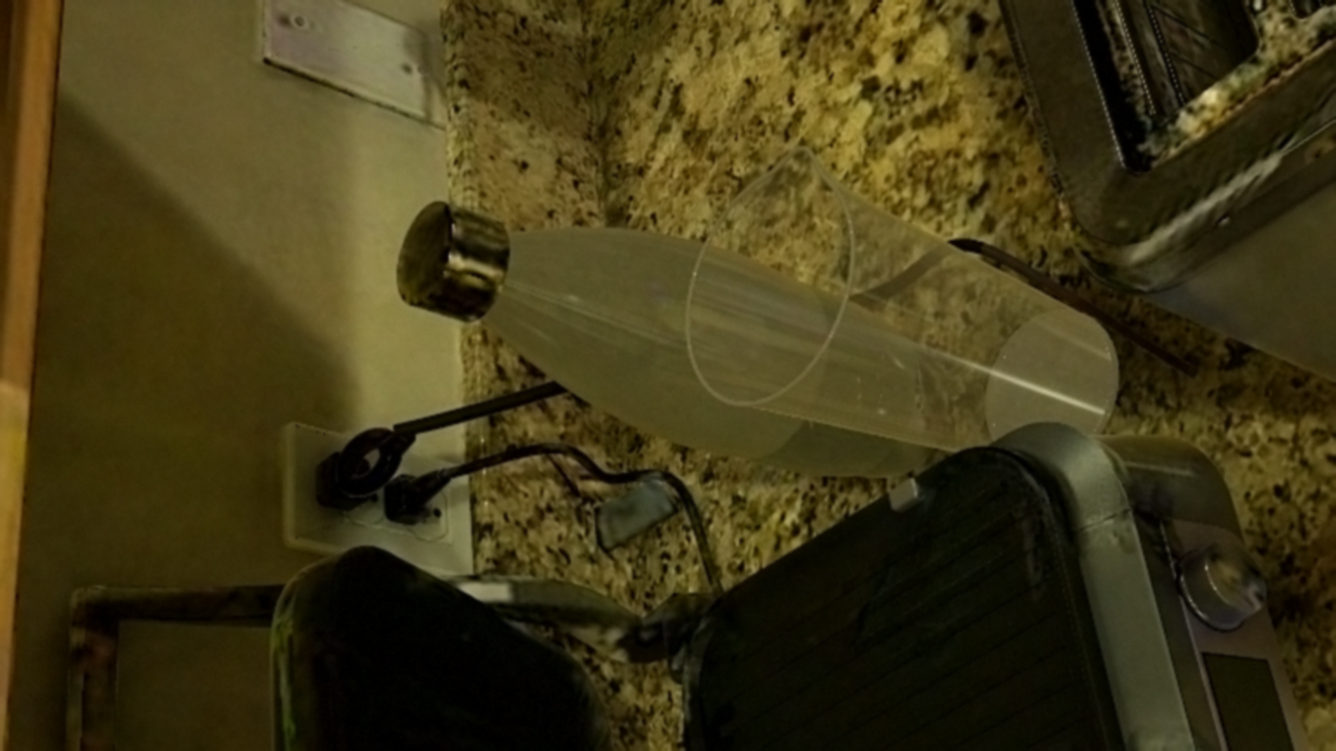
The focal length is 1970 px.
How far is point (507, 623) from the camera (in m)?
0.886
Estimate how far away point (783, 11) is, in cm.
112.2
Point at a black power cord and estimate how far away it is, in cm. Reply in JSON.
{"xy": [336, 471], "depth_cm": 99.0}
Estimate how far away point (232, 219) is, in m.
1.051
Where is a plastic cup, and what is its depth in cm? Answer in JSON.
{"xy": [818, 298], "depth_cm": 86.1}
